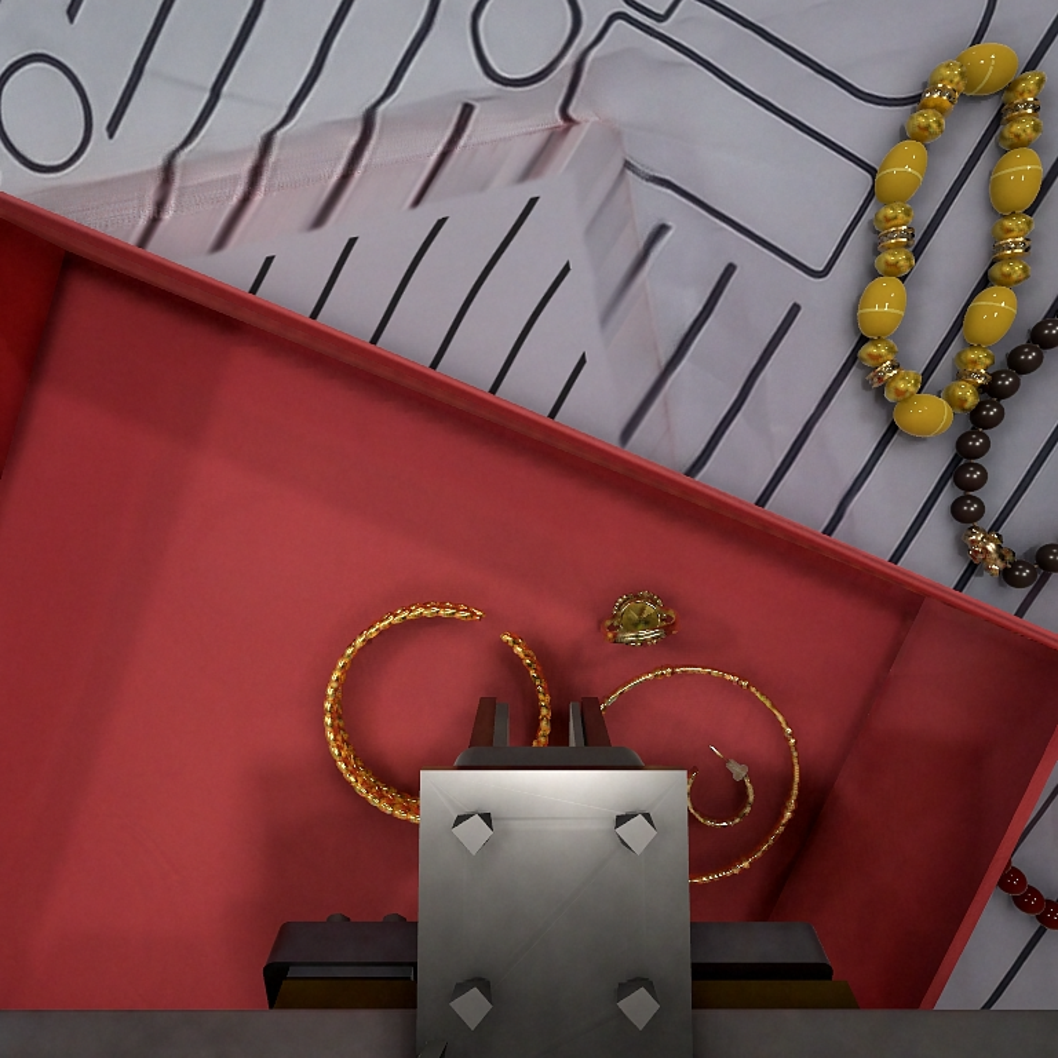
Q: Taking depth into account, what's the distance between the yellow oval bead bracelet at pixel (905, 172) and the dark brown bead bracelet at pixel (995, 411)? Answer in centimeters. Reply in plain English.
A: It comes to 6.1 cm.
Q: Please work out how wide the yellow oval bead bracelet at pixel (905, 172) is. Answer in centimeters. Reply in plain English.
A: About 3.7 cm, judging by the image.
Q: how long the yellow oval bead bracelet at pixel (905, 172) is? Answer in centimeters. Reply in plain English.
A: It's 9.1 cm long.
